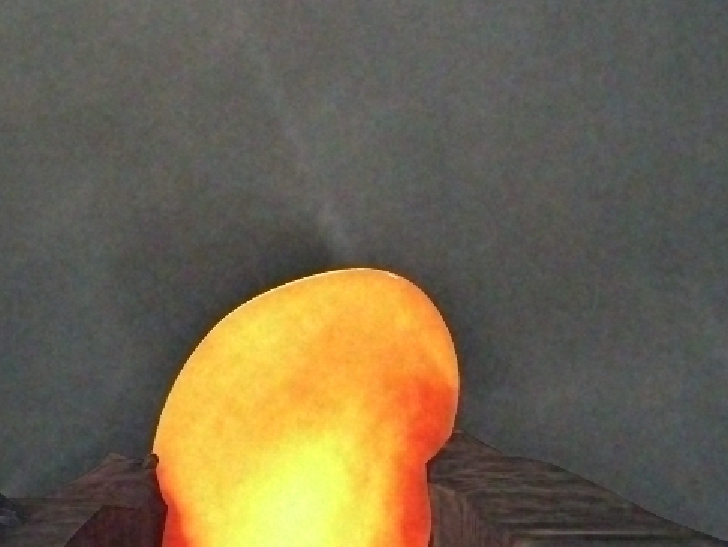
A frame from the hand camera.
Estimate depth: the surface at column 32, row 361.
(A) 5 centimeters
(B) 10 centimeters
B
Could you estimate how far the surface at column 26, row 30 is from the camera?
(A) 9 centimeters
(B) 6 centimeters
A
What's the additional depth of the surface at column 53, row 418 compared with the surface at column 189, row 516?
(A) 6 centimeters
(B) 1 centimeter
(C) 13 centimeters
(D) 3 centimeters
D
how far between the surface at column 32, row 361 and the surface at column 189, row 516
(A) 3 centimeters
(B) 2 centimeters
A
